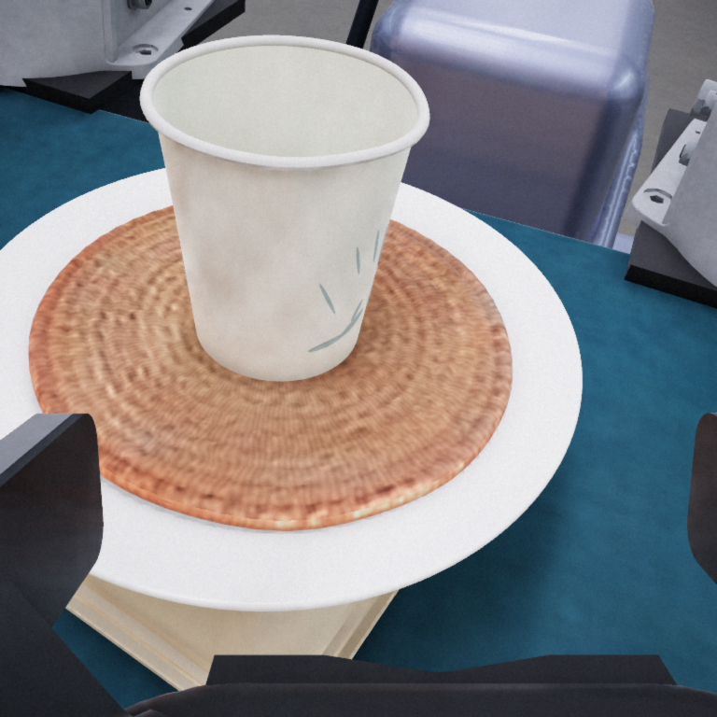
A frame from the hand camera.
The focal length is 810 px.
Any idea how far the point at (513, 549) is from the white paper cup @ (261, 215) (inches)?
6.6

When you look at this photo, can you tell me which of the two, the point at (462, 21) or the white paper cup @ (261, 215), is positioned farther away from the camera that took it?
point at (462, 21)

depth from camera for the point at (63, 462)
(in inches)
4.0

Seen from the camera, which is farther off, the point at (513, 549) or the point at (132, 533)?
point at (513, 549)

Compute the norm of the vector from the point at (605, 557) to the point at (462, 21). (in inches)
16.9

Of the point at (706, 660) and the point at (646, 498), which one is farther from the camera?
point at (646, 498)

Depth to the point at (605, 557), please. (in inches)
11.9

